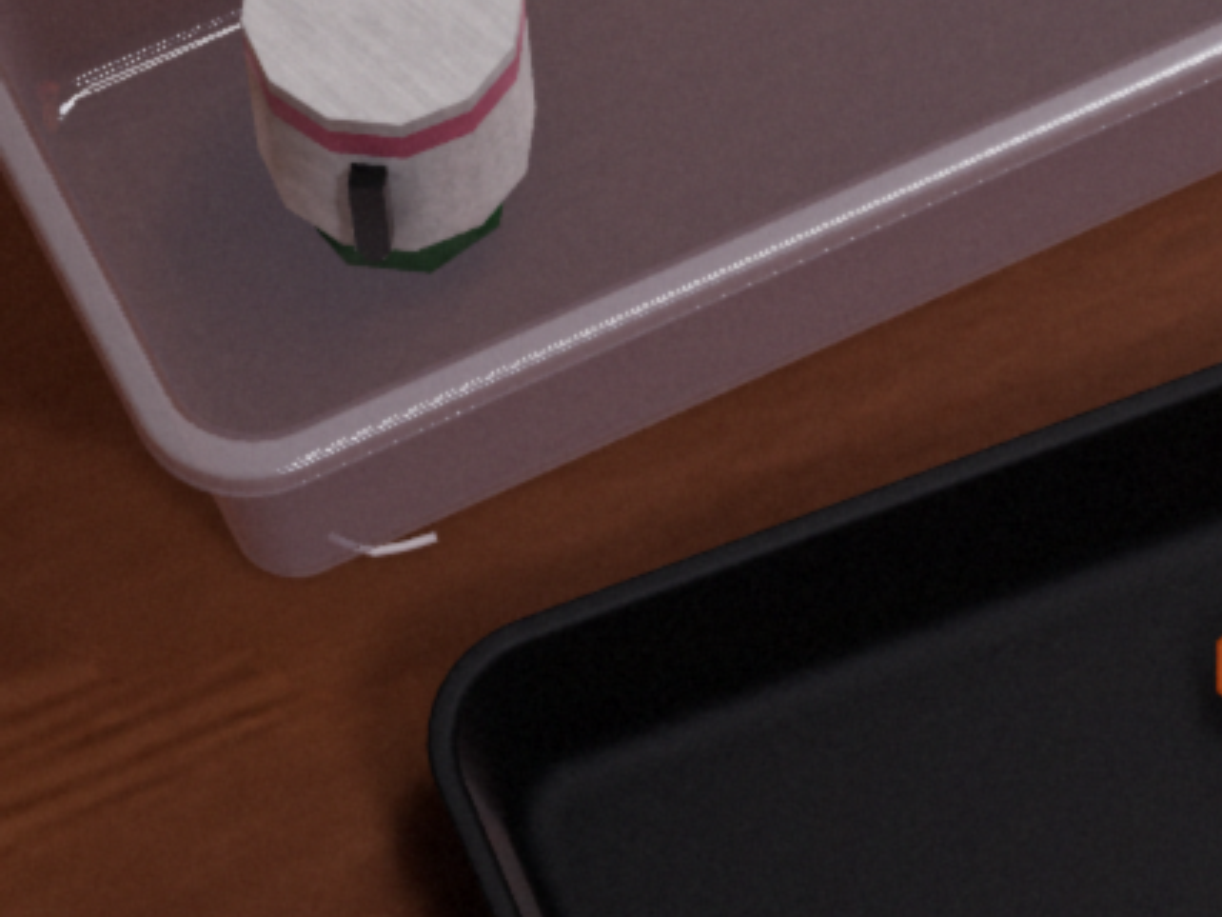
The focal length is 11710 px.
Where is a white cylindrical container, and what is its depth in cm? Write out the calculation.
Location: (426, 24)
Opposite edges: (248, 85), (527, 47)
Apparent size = sqrt((527 - 248)^2 + (85 - 47)^2) = 282 px
True size ≈ 6.3 cm
Distance from the camera = focal length * true size / apparent size = 11710 * 6.3 / 282 = 261.6 cm
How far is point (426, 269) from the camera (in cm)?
261.8
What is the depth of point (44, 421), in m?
2.605
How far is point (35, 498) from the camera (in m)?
2.596
